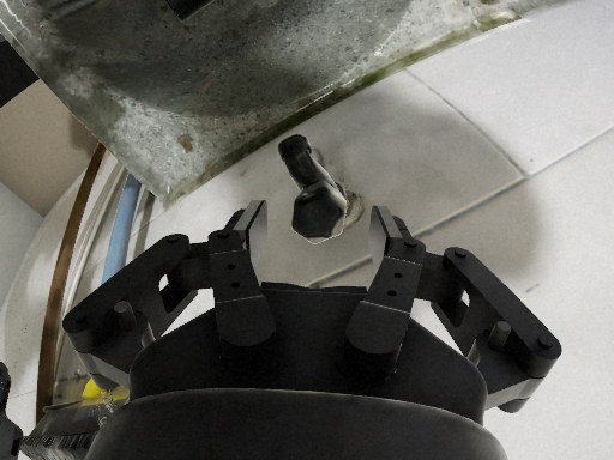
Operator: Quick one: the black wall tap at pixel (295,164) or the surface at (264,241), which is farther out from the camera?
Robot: The black wall tap at pixel (295,164)
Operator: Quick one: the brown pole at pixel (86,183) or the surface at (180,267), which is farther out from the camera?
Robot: The brown pole at pixel (86,183)
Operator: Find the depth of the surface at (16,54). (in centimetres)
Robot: 35.3 centimetres
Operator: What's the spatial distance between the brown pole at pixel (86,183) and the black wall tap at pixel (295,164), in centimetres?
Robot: 53.1 centimetres
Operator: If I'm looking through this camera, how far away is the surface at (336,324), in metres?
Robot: 0.075 metres
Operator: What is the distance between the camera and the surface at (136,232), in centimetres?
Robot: 42.0 centimetres
